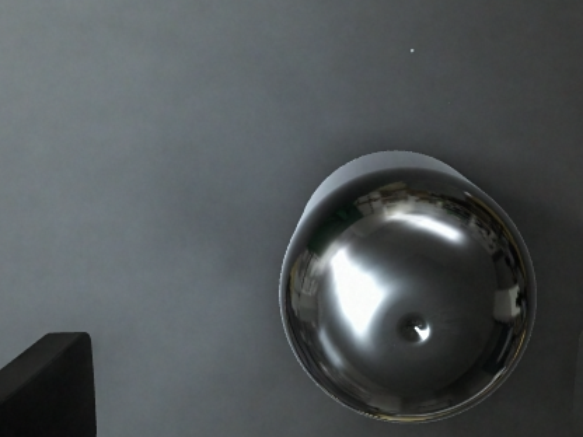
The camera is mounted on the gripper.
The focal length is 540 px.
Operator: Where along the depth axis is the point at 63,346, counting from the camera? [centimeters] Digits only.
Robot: 9.3
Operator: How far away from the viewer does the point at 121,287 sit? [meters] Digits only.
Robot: 0.156
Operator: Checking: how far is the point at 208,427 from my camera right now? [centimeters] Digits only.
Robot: 16.2
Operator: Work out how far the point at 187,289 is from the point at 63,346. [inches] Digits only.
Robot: 2.4
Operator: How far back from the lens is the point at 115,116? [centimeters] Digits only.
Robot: 14.6
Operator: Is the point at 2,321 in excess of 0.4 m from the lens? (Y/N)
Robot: N
